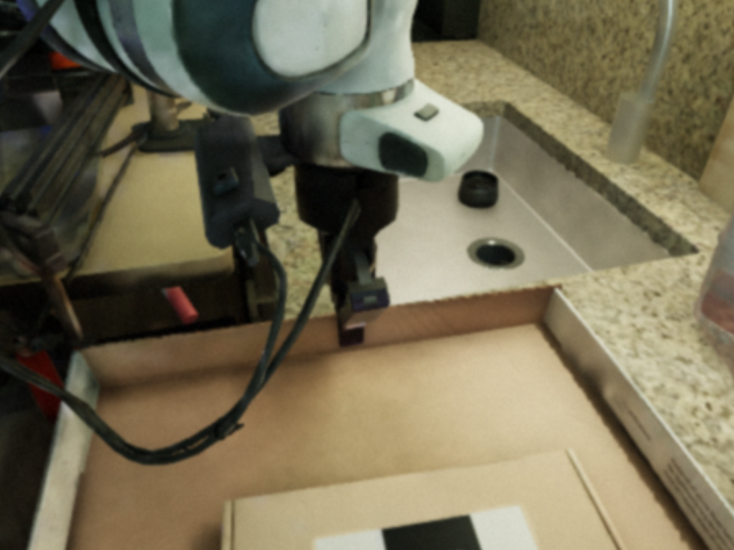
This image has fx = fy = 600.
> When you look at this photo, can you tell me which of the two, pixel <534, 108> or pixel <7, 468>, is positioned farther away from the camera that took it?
Pixel <7, 468>
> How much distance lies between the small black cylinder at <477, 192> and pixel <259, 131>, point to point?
37.0 cm
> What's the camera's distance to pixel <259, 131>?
92.0 cm
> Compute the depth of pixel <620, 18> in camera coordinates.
91.6 cm
